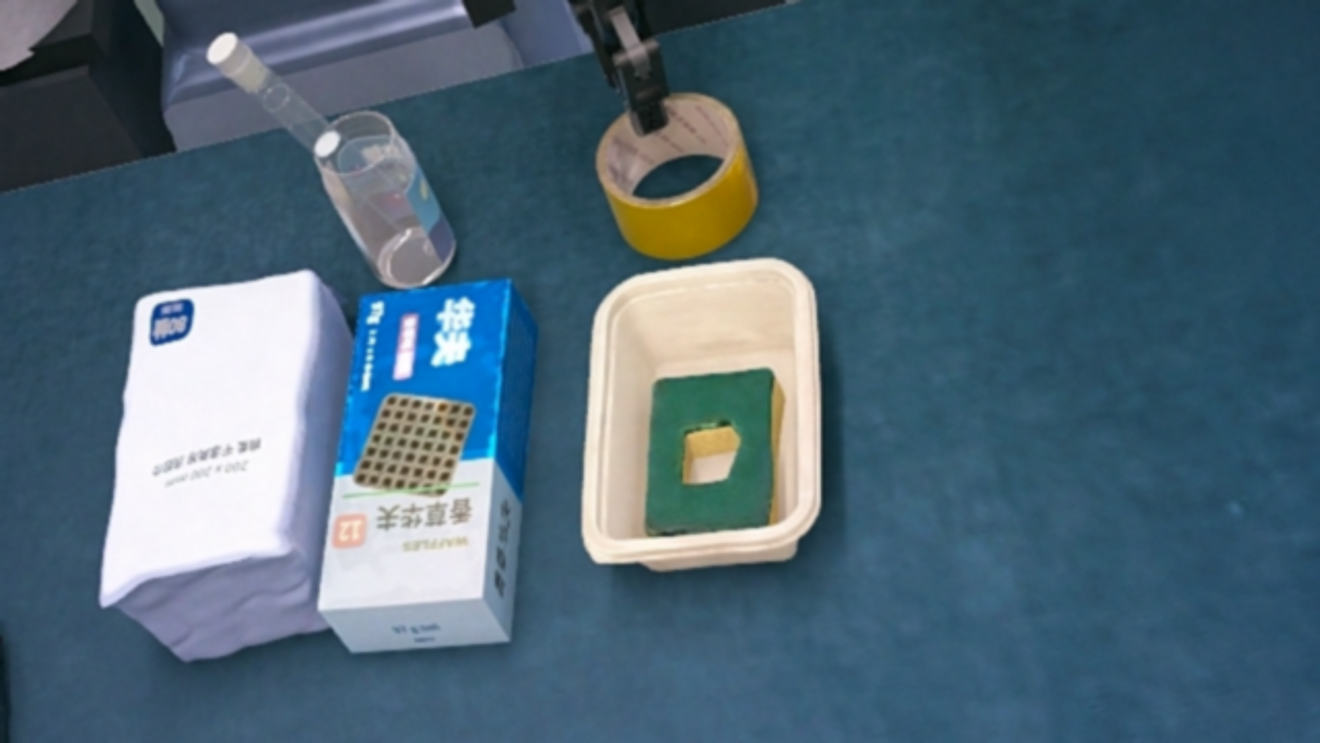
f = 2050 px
1. width of the blue box at 440,465? In inches, please.
4.2 inches.
